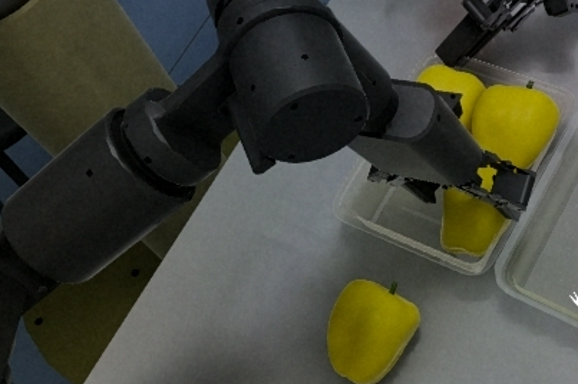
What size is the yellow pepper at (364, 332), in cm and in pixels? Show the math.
Real span ~ 9.3 cm
Opposite edges: (339, 374), (396, 282)
Apparent span = sqrt((396 - 339)**2 + (374 - 282)**2) = 108 px
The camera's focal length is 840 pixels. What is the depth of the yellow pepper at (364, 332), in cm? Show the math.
Distance = focal length * real span / apparent span = 840 * 9.3 / 108 = 72.3 cm
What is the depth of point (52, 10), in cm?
72.1
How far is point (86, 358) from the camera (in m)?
1.235
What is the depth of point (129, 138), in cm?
44.7
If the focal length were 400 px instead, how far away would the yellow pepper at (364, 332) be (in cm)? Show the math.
Distance = focal length * real span / apparent span = 400 * 9.3 / 108 = 34.4 cm
